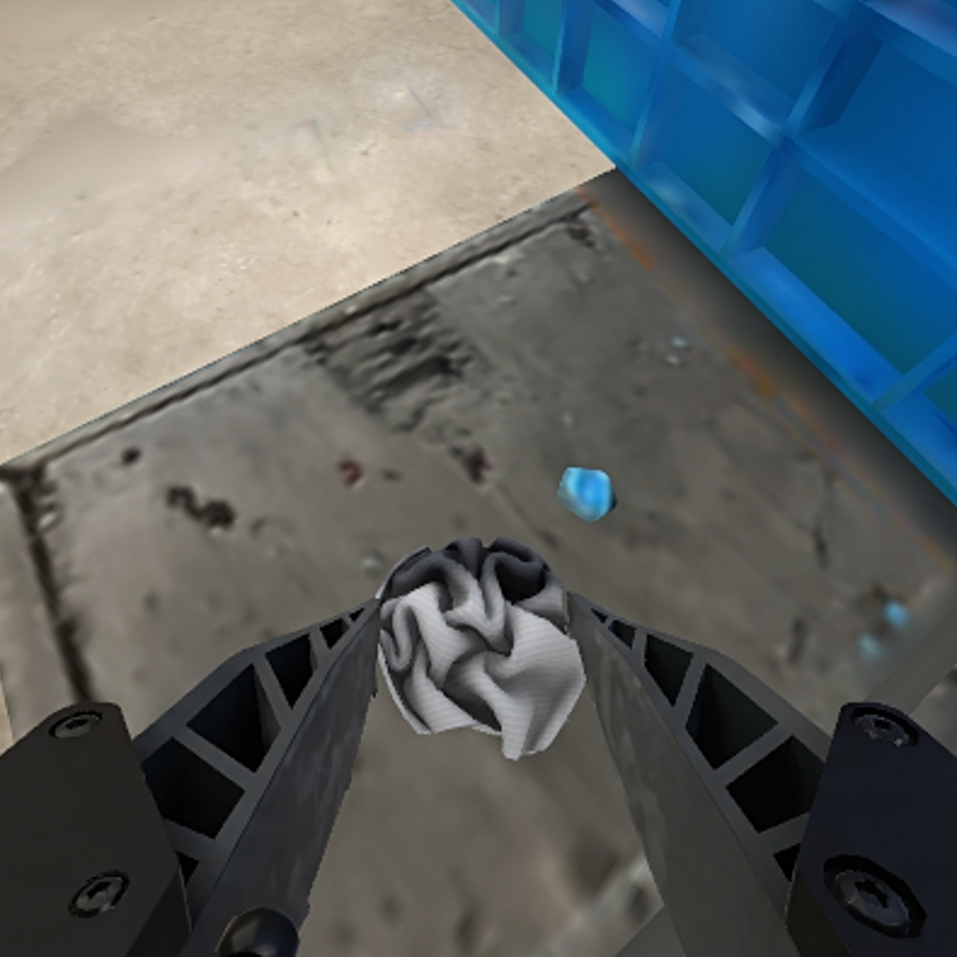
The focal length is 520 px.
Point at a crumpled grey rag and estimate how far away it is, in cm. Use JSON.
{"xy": [500, 679], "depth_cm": 10.9}
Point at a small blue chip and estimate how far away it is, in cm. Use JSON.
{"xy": [599, 497], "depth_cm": 15.6}
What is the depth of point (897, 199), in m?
0.125
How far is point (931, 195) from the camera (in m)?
0.125
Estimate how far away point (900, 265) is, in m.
0.139
